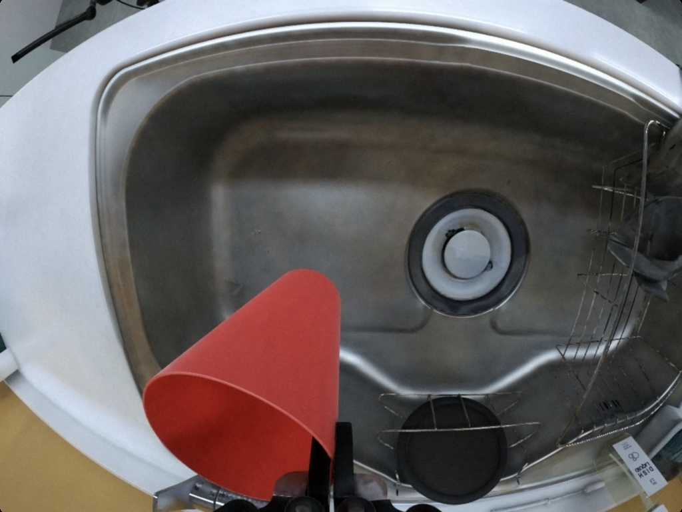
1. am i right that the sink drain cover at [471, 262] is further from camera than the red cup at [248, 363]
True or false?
true
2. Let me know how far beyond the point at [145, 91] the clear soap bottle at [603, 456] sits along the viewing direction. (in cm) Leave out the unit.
3.8
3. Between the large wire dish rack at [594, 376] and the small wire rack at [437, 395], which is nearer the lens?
large wire dish rack
